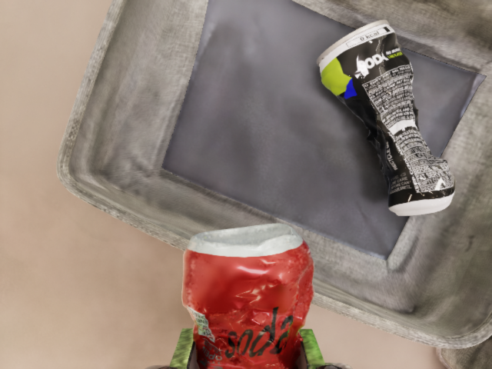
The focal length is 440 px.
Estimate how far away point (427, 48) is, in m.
0.334
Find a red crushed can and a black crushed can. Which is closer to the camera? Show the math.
Red crushed can: at (224, 296), depth ≈ 16.5 cm
Black crushed can: at (419, 186), depth ≈ 27.9 cm
Compare the depths: 16.5 < 27.9
Closer: red crushed can
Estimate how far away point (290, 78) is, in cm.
33.8
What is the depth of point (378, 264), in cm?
34.4
